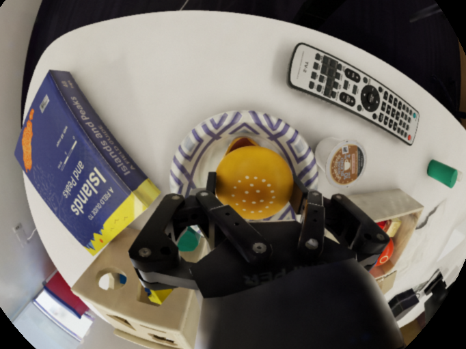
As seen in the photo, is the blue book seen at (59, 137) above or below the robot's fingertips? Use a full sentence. The blue book seen at (59, 137) appears above the robot's fingertips in the photo.
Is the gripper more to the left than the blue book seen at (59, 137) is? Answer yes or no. No.
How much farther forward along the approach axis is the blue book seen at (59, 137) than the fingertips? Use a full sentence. Only counting the approach direction, the blue book seen at (59, 137) is forward of the fingertip plane by 1.7 cm.
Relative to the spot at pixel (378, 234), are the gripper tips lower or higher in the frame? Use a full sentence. In the frame, the gripper tips appear higher than the spot at pixel (378, 234).
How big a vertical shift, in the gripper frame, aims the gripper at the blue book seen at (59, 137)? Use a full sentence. Relative to where the jaws point in the wrist view, the blue book seen at (59, 137) is 4.2 cm up.
